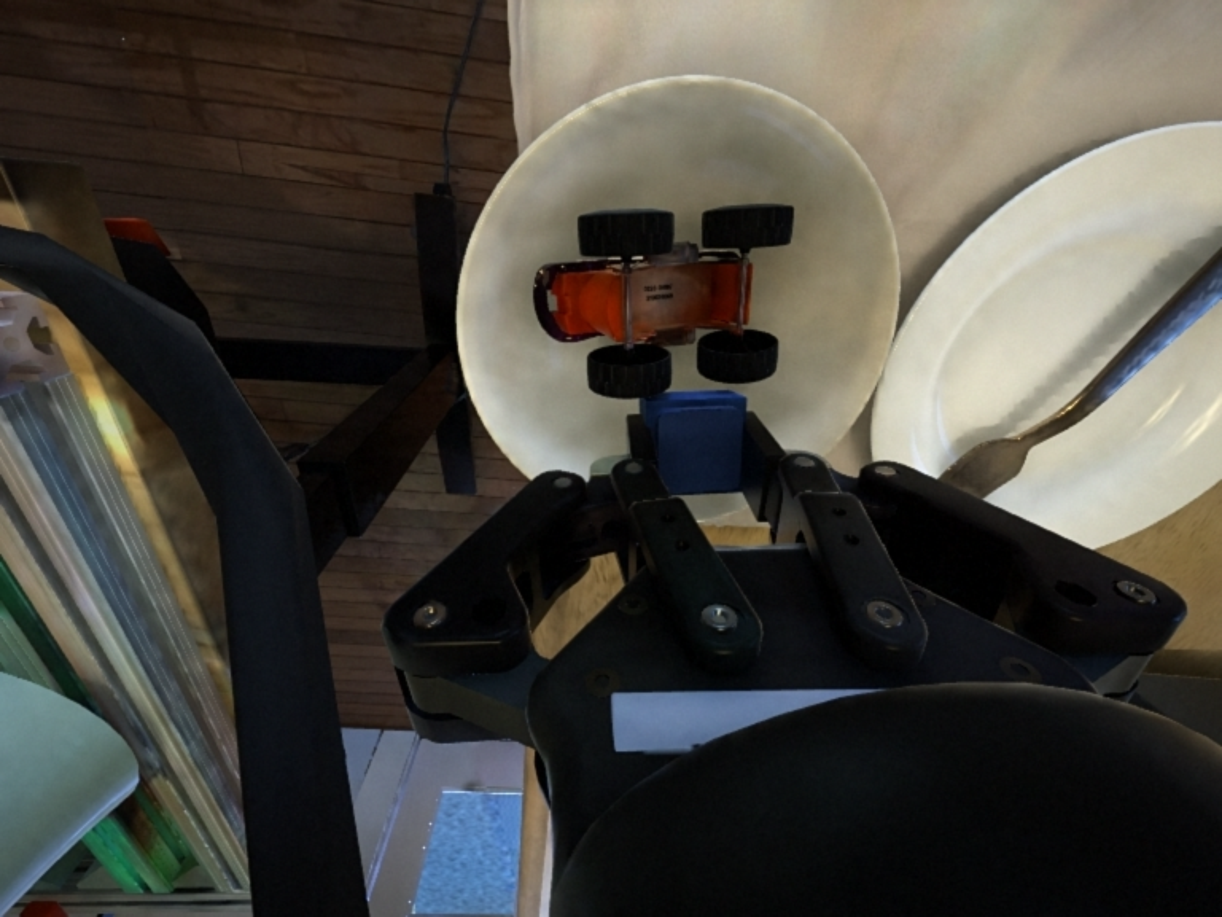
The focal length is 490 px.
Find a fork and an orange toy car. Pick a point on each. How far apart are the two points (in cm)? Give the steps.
Fork: pixel (1175, 320), depth ≈ 17.8 cm
Orange toy car: pixel (637, 311), depth ≈ 16.8 cm
Offset in the image plane ≈ 19.6 cm
Depth offset = 17.8 - 16.8 = 1.0 cm
Distance = sqrt(offset in the image plane^2 + depth offset^2) = sqrt(19.6^2 + 1.0^2) = 19.6 cm
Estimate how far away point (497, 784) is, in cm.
161.9
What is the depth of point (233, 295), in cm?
104.1
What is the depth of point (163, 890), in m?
0.405
